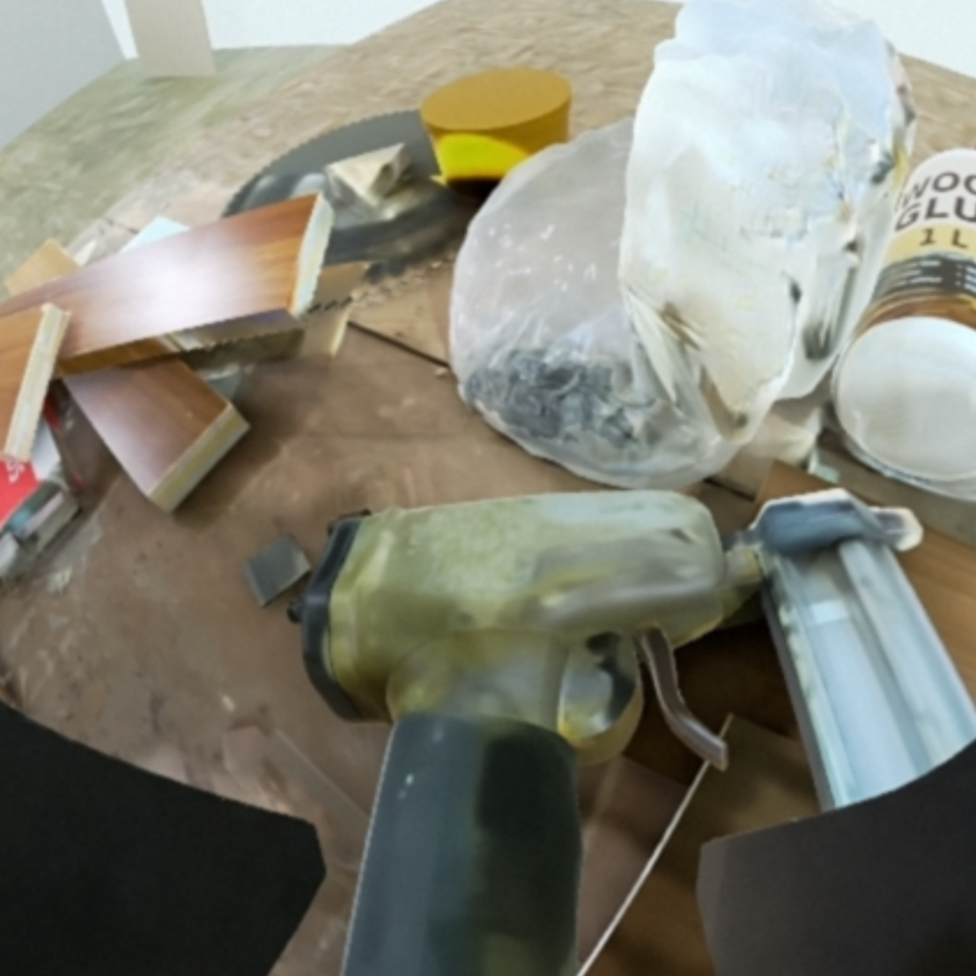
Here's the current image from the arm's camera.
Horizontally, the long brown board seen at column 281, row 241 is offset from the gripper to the left.
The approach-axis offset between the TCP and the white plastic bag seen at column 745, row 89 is 0.070 m.
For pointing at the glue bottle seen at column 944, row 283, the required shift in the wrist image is up.
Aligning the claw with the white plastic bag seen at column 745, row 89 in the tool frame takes 0.055 m right and 0.155 m up.
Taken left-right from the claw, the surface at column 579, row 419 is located 0.011 m right.
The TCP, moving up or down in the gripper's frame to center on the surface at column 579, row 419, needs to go 0.065 m up.
